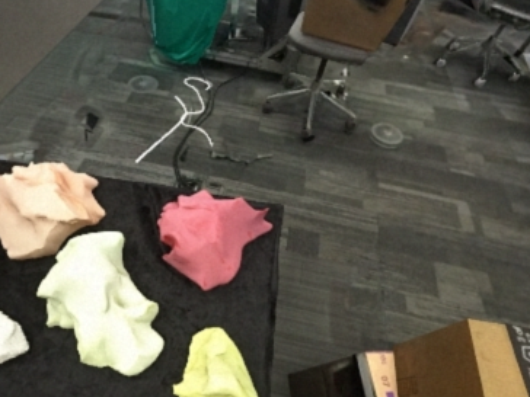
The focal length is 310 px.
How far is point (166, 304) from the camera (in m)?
0.504
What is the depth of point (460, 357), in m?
0.605
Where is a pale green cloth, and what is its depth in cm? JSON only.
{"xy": [72, 288], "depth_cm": 43.0}
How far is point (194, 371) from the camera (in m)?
0.401
